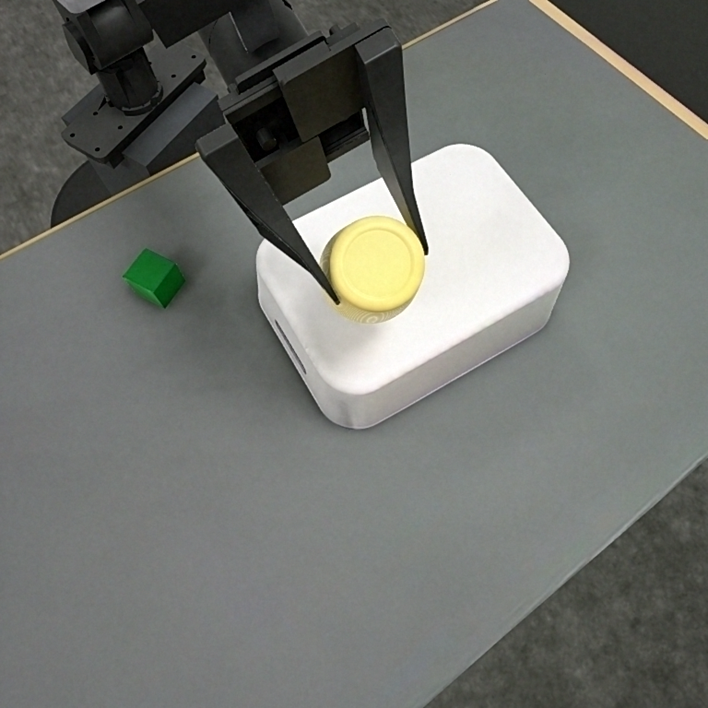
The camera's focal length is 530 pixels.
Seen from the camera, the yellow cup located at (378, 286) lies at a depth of 31.7 centimeters.
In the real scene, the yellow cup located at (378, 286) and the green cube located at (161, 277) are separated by 31.1 centimeters, point to point.
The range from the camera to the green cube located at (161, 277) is 54.2 centimeters.
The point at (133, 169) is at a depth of 67.2 centimeters.
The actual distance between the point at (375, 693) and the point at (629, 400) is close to 36.5 centimeters.
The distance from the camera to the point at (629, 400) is 53.8 centimeters.
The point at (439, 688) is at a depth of 44.5 centimeters.
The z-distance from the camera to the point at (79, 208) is 128.1 centimeters.
